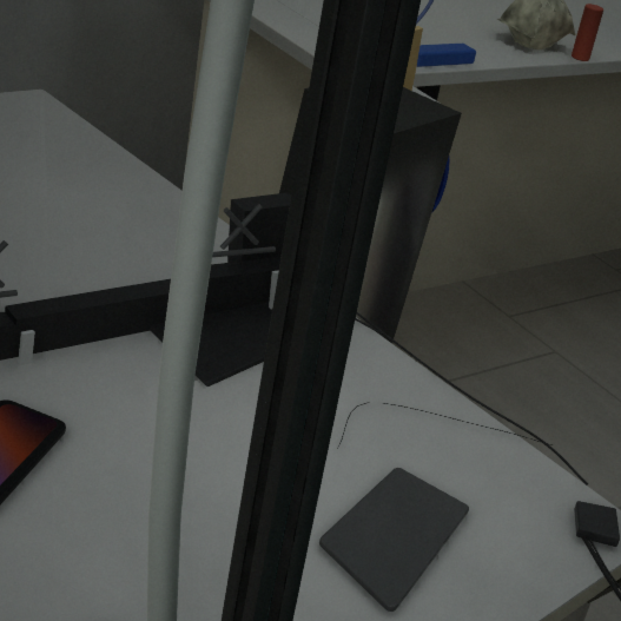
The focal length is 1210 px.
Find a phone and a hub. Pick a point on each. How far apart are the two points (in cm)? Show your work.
Phone: at (10, 449), depth ~ 107.6 cm
Hub: at (606, 529), depth ~ 114.7 cm
Difference across the image ~ 55.0 cm
Depth difference = 114.7 - 107.6 = 7.1 cm
Straight-line distance = sqrt(difference across the image**2 + depth difference**2) = sqrt(55.0**2 + 7.1**2) = 55.5 cm
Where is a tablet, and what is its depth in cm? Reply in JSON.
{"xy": [405, 528], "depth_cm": 109.6}
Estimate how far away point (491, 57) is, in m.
2.178
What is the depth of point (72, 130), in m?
1.704
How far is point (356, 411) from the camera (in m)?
1.252
